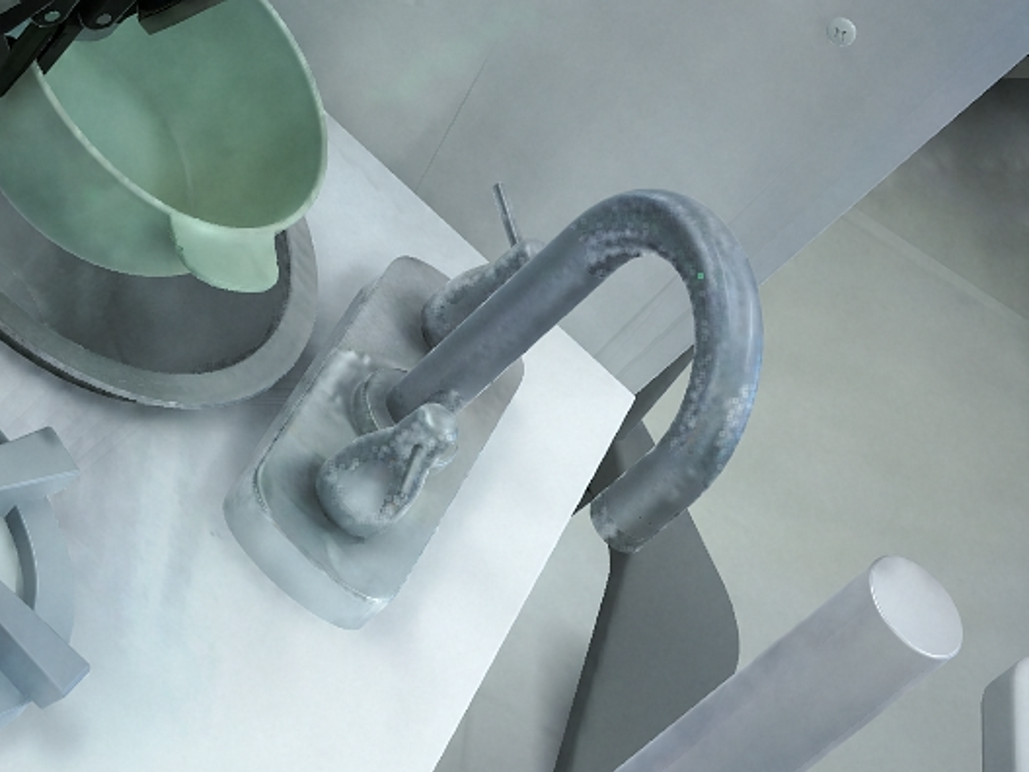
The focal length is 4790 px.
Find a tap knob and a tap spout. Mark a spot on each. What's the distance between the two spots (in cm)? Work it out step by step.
Tap knob: at (349, 480), depth ≈ 141.8 cm
Tap spout: at (474, 361), depth ≈ 144.3 cm
Gap across the image ≈ 5.2 cm
Depth gap = 144.3 − 141.8 = 2.5 cm
Straight-line distance = √(gap across the image² + depth gap²) = √(5.2² + 2.5²) = 5.8 cm
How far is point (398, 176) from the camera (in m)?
1.578
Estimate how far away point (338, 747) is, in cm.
140.0
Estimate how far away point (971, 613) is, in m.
3.222
